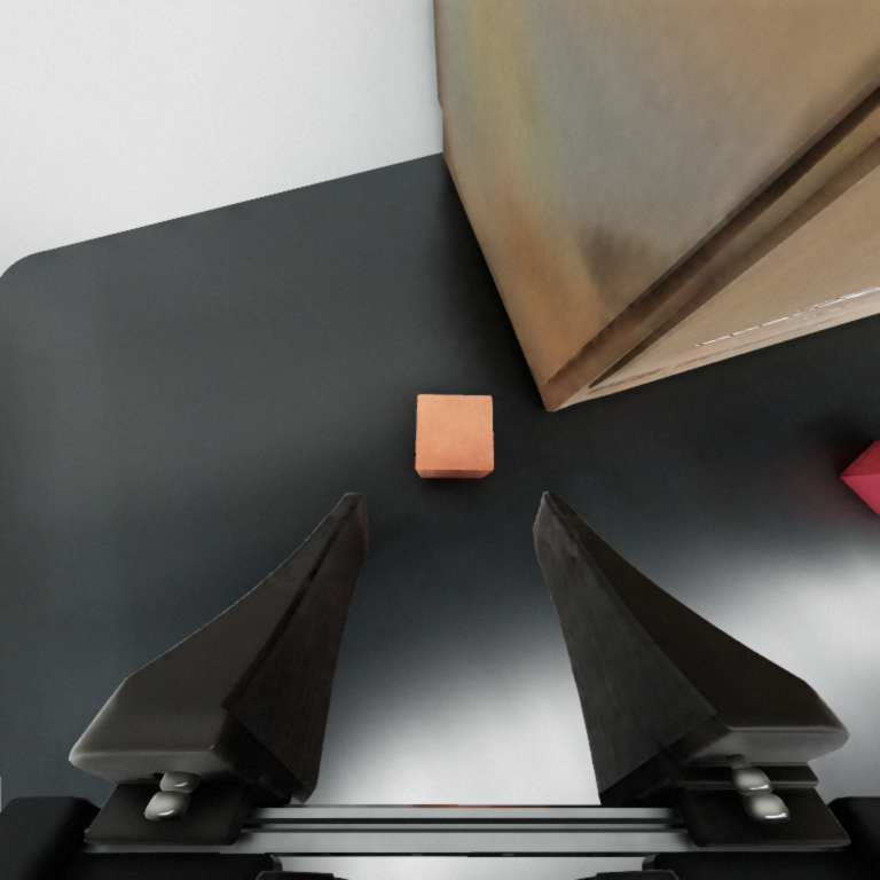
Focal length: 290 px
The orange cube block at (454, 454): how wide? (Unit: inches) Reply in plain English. Probably around 1.3 in.
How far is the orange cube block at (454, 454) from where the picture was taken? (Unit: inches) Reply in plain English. Roughly 5.1 in.
